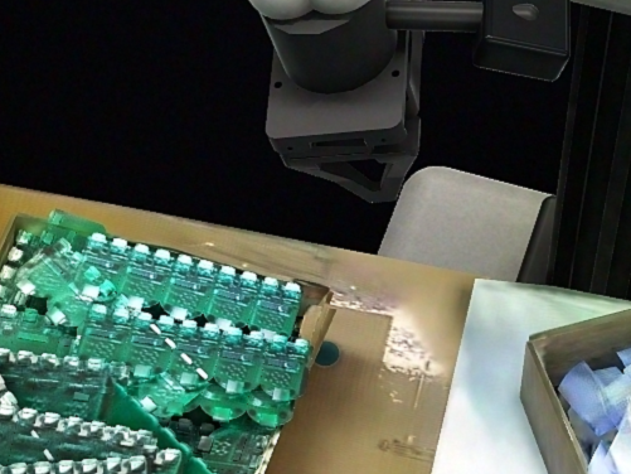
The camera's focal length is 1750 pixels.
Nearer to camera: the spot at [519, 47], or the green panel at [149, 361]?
The spot at [519, 47]
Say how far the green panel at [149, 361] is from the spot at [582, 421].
About 26.5 cm
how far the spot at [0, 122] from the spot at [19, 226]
About 107.7 cm
